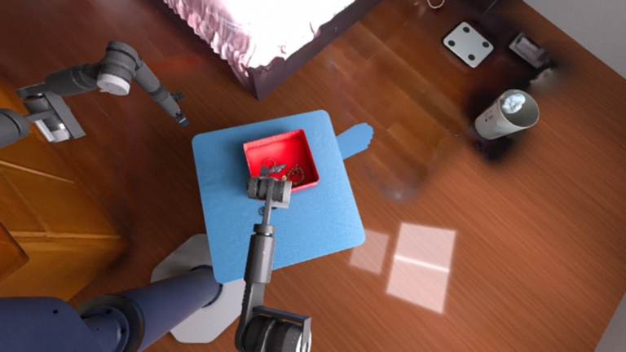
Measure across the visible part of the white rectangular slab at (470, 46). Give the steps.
Actual size: about 31.1 cm
Edge pixels: (452, 31), (484, 58)
Size in pixels = sqrt((484 - 452)^2 + (58 - 31)^2) = 42 px
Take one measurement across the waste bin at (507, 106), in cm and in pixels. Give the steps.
Actual size: about 23.1 cm
Edge pixels: (499, 97), (511, 132)
Size in pixels = sqrt((511 - 499)^2 + (132 - 97)^2) = 37 px
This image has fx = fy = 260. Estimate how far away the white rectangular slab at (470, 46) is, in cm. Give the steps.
Distance = focal length * actual size / size in pixels = 260 * 31.1 / 42 = 192.5 cm
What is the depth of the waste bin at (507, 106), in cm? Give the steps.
Distance = focal length * actual size / size in pixels = 260 * 23.1 / 37 = 162.3 cm
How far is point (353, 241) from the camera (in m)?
1.026
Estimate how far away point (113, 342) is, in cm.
61.0
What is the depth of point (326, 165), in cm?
109.4
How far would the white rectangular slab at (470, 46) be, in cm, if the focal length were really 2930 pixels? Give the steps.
Distance = focal length * actual size / size in pixels = 2930 * 31.1 / 42 = 2169.6 cm
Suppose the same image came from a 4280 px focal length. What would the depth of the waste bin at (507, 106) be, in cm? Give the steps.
Distance = focal length * actual size / size in pixels = 4280 * 23.1 / 37 = 2672.1 cm
